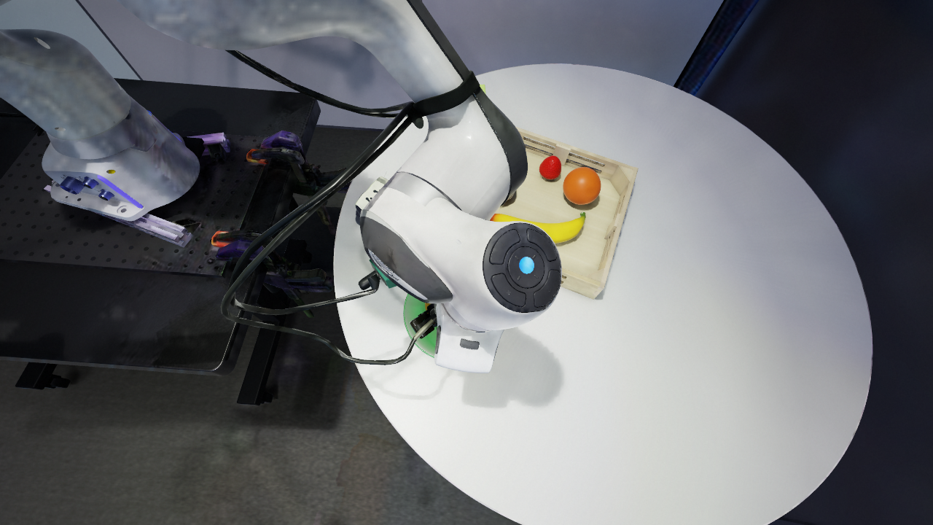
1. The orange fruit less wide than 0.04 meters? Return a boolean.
False
